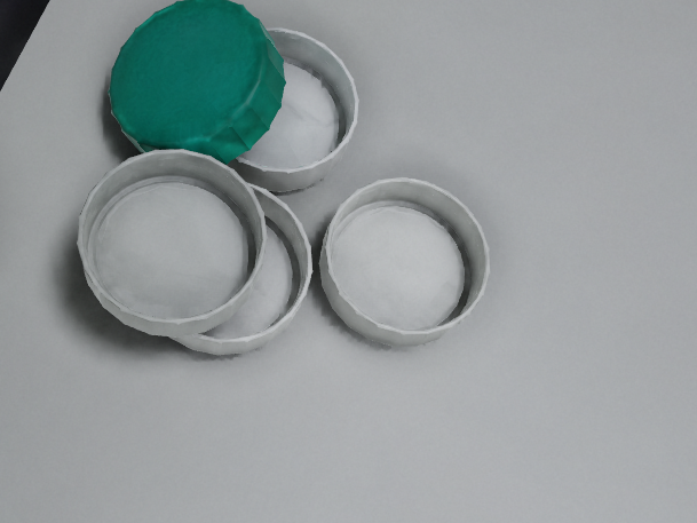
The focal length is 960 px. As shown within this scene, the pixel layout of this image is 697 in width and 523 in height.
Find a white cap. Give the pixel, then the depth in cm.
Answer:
(177,210), 21.6 cm

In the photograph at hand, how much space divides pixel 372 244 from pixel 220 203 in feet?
0.133

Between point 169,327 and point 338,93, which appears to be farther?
point 338,93

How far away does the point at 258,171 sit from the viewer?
22.6cm

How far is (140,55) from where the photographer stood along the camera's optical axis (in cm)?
22.9

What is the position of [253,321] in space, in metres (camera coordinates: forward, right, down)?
(0.223, -0.022, 0.014)

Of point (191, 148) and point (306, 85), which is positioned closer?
point (191, 148)

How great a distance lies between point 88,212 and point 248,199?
3.4cm

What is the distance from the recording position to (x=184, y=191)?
0.218 m

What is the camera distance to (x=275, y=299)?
226mm

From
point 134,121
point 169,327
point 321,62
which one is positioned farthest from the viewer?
point 321,62

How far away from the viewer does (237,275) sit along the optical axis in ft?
0.700

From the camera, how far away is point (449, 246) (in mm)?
240

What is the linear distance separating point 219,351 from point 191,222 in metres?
0.030

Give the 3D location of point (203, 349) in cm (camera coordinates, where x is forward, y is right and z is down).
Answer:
(21.6, -3.3, 2.0)

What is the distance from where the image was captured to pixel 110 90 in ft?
0.746

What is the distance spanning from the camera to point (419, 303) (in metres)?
0.233
